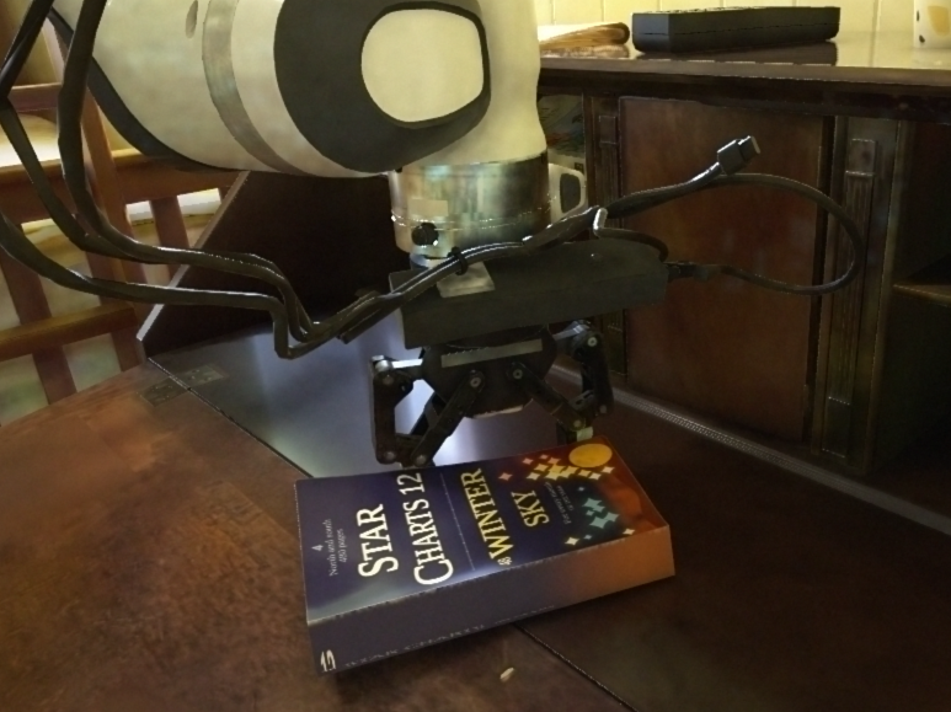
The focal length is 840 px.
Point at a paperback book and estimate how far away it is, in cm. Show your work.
Pixel: (591, 510)
Edge pixels: (303, 578), (669, 526)
Apparent span = √((669 - 303)² + (578 - 526)²) = 370 px
Real span ≈ 19.2 cm
Depth = focal length · real span / apparent span = 840 · 19.2 / 370 = 43.6 cm
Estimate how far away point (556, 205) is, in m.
0.485
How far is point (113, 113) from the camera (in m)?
0.395
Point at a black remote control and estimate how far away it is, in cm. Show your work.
Pixel: (774, 21)
Edge pixels: (631, 34), (838, 22)
Apparent span = √((838 - 631)² + (34 - 22)²) = 207 px
Real span ≈ 16.0 cm
Depth = focal length · real span / apparent span = 840 · 16.0 / 207 = 64.9 cm
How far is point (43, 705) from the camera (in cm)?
43.7
